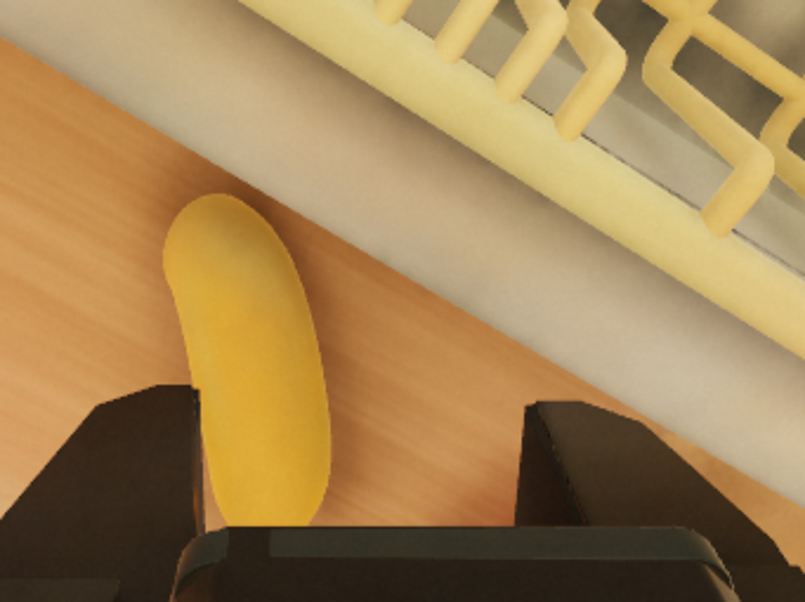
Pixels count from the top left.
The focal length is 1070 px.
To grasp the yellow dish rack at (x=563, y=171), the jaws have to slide right.
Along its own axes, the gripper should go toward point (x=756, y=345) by 5.4 centimetres right and 0.7 centimetres up.
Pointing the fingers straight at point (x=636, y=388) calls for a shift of 3.9 centimetres right and 0.0 centimetres up.
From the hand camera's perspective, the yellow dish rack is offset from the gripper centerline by 3.3 centimetres up.
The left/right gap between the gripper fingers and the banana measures 1.9 centimetres left.
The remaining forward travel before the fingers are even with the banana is 7.7 centimetres.
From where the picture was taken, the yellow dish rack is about 12.6 centimetres away.
